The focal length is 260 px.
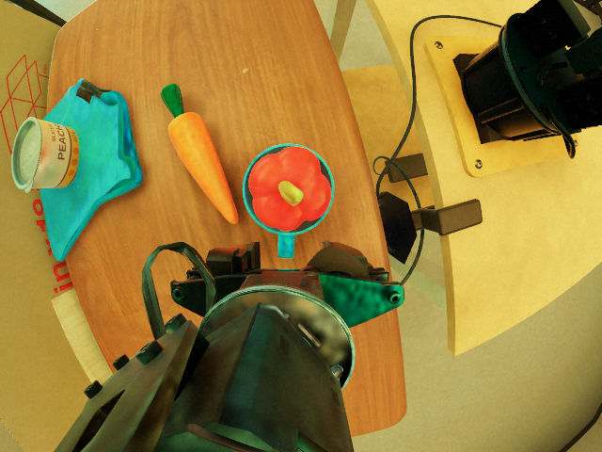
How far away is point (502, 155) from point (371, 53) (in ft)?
2.891

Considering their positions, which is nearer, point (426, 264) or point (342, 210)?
point (342, 210)

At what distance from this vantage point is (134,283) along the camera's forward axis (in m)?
0.206

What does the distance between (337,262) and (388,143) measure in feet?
2.381

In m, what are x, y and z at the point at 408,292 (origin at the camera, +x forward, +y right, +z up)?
(0.931, 0.421, -0.259)

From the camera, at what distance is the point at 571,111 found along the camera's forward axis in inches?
3.82

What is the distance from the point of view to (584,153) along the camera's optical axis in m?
0.195

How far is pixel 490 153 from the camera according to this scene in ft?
0.629

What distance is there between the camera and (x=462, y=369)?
98.1cm

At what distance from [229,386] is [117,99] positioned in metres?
0.256

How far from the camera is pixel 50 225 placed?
0.623 feet

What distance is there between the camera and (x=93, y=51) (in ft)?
0.584

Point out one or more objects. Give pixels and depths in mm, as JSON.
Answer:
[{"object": "can", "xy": [61, 142], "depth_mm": 150}, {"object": "blue folded cloth", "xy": [91, 108], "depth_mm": 165}, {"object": "orange carrot", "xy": [185, 136], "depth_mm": 165}, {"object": "red bell pepper", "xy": [284, 195], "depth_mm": 127}]

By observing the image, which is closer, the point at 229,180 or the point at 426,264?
the point at 229,180

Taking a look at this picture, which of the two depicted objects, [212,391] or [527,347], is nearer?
[212,391]

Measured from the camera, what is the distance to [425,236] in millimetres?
907

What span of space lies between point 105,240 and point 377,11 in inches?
13.74

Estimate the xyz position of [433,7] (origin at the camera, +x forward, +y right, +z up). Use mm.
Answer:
(181, 141, 234)
